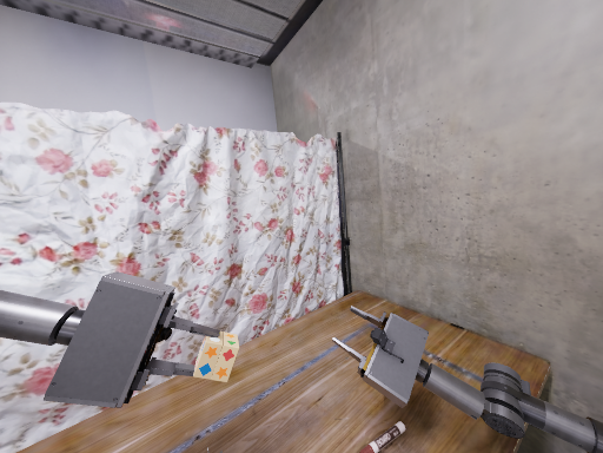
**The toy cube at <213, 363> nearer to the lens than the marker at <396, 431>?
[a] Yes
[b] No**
[a]

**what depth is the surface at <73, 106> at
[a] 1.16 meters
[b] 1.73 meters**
[a]

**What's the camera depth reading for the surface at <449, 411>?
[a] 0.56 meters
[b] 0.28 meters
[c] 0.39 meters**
[a]

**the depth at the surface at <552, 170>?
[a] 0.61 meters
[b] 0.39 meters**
[a]

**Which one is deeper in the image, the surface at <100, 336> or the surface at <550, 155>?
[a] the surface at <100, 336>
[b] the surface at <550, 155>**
[b]

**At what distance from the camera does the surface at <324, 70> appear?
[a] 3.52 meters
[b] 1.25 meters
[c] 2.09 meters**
[b]

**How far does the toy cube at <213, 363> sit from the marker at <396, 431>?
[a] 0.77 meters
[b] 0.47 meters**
[b]

